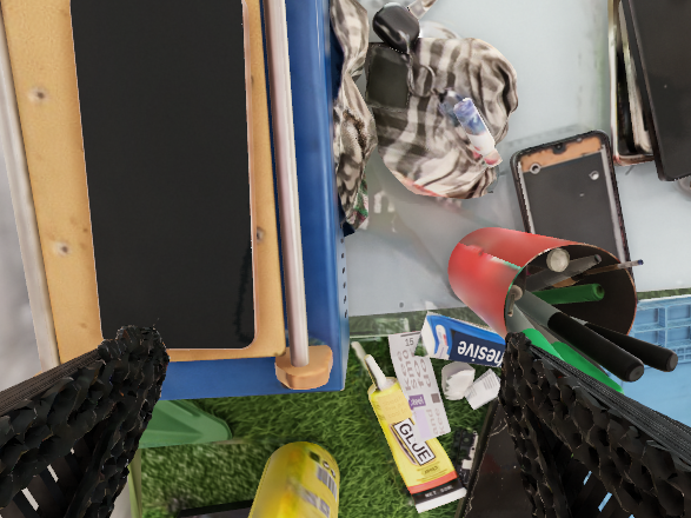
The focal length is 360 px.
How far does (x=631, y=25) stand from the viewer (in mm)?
234

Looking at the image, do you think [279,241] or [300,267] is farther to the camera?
[279,241]

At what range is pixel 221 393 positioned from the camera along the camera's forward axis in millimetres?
218

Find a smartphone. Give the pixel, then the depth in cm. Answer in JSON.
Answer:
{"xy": [195, 273], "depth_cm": 17.0}

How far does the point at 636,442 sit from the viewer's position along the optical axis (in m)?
0.055

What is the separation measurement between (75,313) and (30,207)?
5.5cm

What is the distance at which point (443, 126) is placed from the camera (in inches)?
9.89

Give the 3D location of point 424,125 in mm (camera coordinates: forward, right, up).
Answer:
(253, 56, 95)

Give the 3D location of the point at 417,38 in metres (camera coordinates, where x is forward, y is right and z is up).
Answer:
(0.246, 0.050, 0.154)

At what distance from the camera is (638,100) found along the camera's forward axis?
24.9 cm

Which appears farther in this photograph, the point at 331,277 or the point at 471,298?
the point at 471,298

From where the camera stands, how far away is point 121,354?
0.083m

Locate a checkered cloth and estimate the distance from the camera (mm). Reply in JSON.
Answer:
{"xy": [433, 128], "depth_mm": 253}

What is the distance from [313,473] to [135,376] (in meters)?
0.244

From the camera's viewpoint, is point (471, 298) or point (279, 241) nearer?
point (279, 241)

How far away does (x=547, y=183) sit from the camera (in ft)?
0.890

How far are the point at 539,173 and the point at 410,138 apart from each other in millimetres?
105

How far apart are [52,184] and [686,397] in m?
0.476

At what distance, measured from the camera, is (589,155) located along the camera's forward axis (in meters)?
0.267

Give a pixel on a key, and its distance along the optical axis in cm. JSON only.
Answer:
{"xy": [398, 24], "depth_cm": 24.4}
